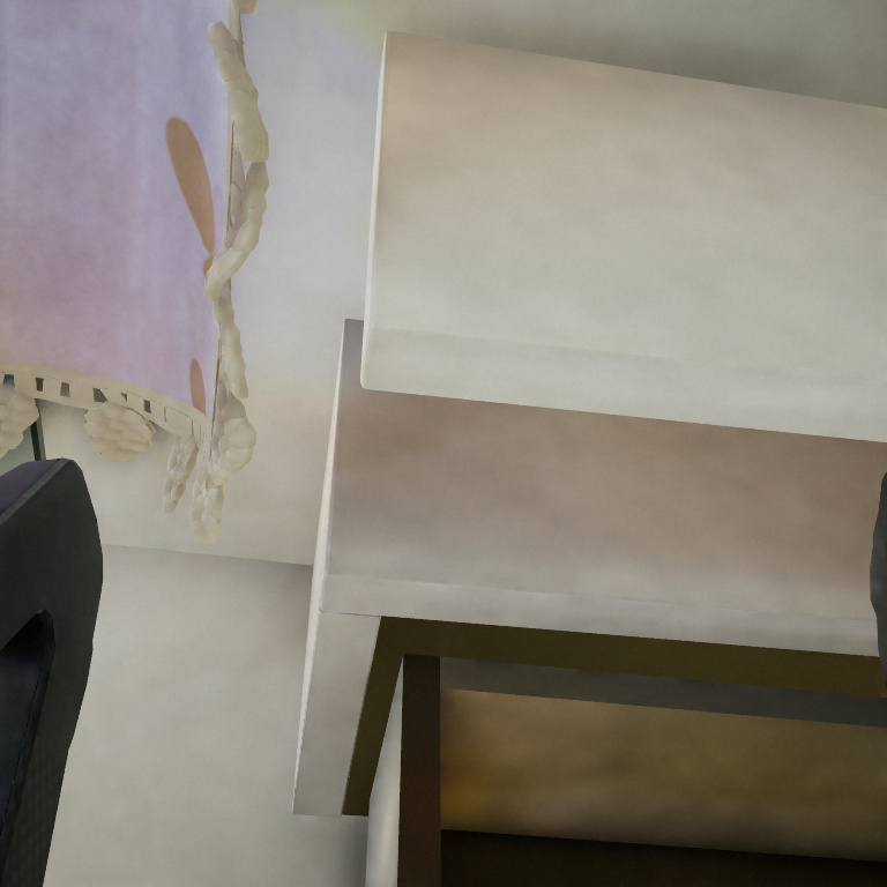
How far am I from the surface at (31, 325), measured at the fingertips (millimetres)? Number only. 259
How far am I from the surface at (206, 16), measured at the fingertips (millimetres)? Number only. 185
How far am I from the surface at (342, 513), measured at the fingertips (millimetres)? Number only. 176
